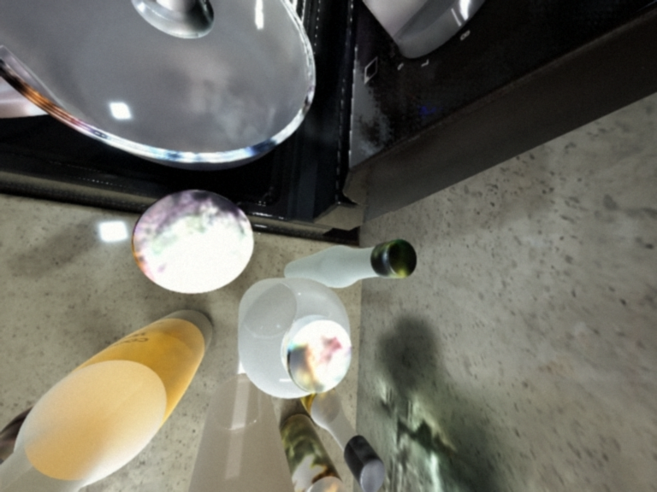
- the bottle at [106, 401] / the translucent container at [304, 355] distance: 9.3 cm
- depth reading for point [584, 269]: 13.4 cm
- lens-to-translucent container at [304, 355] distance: 11.6 cm
